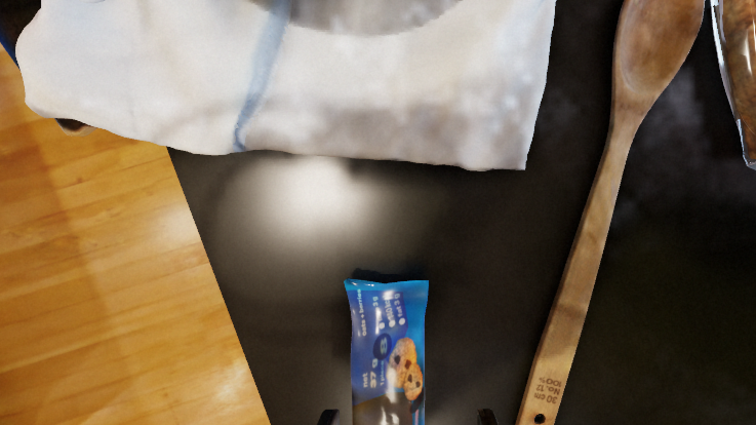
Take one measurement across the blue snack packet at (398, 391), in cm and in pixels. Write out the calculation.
Real size: about 4.2 cm
Opposite edges: (351, 392), (424, 391)
Size in the image = sqrt((424 - 351)^2 + (392 - 391)^2) = 73 px
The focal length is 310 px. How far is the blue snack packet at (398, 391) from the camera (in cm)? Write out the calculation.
Distance = focal length * real size / size in the image = 310 * 4.2 / 73 = 17.8 cm
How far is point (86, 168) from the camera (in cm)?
88.1
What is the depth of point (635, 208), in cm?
19.6
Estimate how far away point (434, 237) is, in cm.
18.9
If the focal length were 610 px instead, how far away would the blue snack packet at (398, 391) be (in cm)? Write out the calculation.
Distance = focal length * real size / size in the image = 610 * 4.2 / 73 = 35.1 cm
